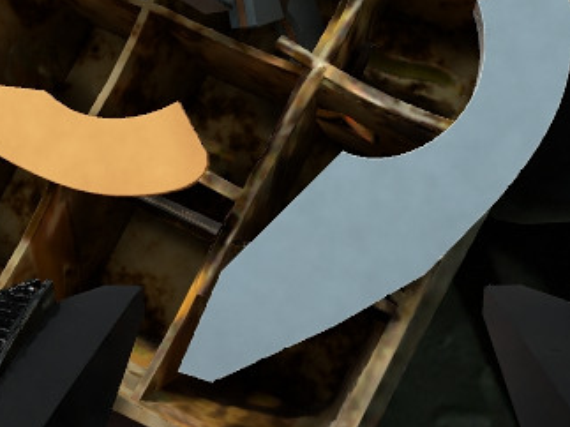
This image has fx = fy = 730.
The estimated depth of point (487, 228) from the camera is 72.5 centimeters.
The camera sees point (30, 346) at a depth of 14.3 centimeters.
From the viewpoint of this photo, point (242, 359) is 26.1 centimeters away.
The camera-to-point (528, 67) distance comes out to 25.4 centimeters.
